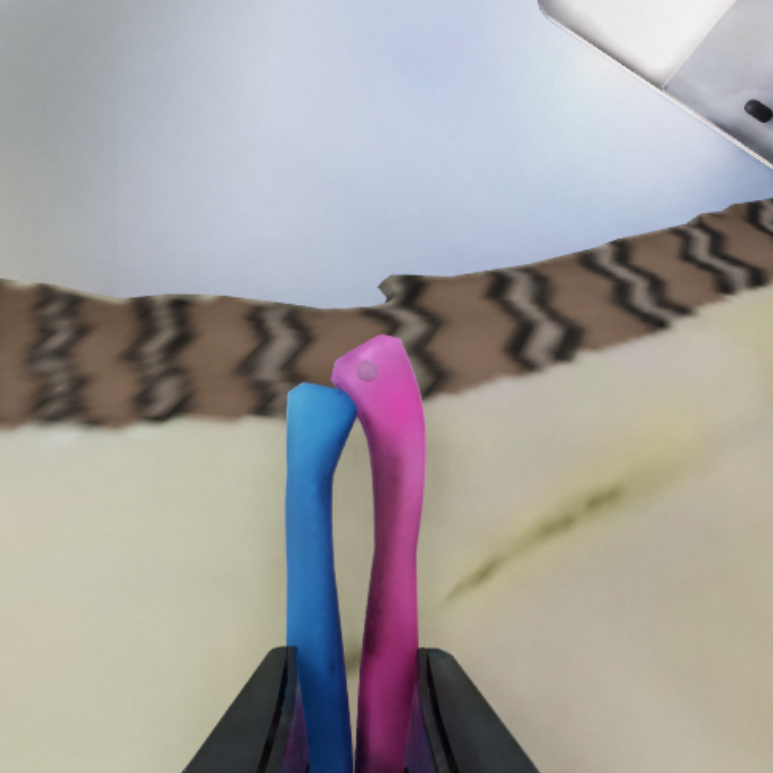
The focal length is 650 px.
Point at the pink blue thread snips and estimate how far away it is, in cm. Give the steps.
Pixel: (393, 435)
Opposite edges: (286, 568), (416, 568)
Apparent span = 416 − 286 = 130 px
True span ≈ 1.6 cm
Depth = focal length × true span / apparent span = 650 × 1.6 / 130 = 8.0 cm
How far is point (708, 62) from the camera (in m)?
0.23
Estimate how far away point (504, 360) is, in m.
0.12
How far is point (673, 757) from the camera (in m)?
0.10
